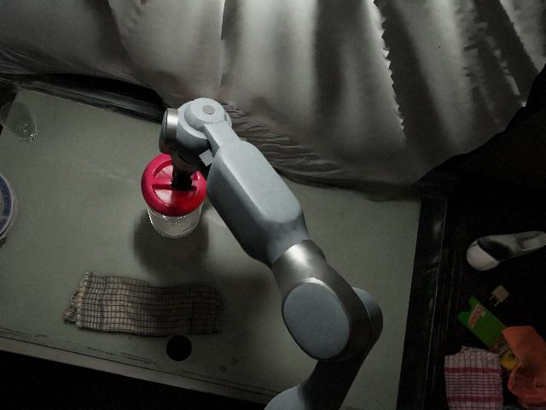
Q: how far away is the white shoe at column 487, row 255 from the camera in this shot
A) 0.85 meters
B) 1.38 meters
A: B) 1.38 meters
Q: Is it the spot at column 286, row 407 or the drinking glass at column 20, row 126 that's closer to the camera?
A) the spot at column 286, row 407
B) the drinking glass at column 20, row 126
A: A) the spot at column 286, row 407
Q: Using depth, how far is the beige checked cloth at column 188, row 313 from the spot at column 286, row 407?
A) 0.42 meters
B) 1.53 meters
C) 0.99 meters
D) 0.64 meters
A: D) 0.64 meters
